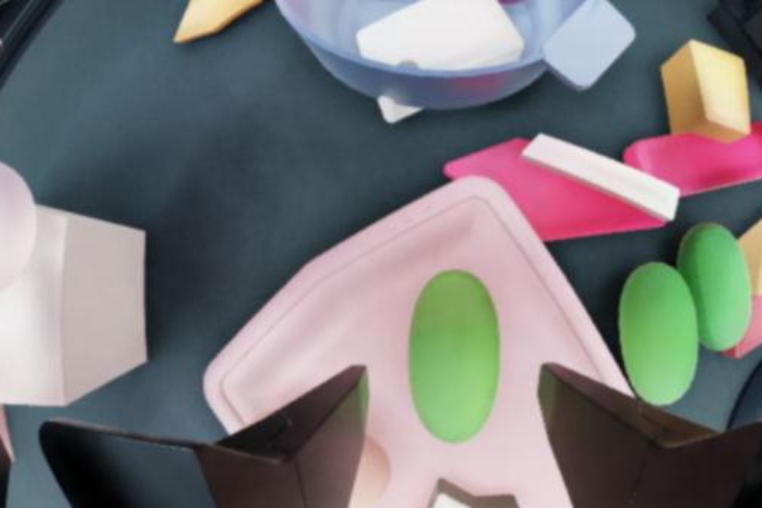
<question>Hey, how wide's the green ellipsoid near <436, 355>?
A. 5.4 centimeters
B. 15.1 centimeters
C. 3.2 centimeters
D. 9.0 centimeters</question>
<answer>C.</answer>
<question>What would a ruler say the green ellipsoid near <436, 355> is, lengthwise?
A. 18.6 centimeters
B. 3.4 centimeters
C. 10.6 centimeters
D. 6.0 centimeters</question>
<answer>D.</answer>
<question>Depth estimate for the green ellipsoid near <436, 355>, please.
A. 13.2 centimeters
B. 24.8 centimeters
C. 3.7 centimeters
D. 7.0 centimeters</question>
<answer>A.</answer>
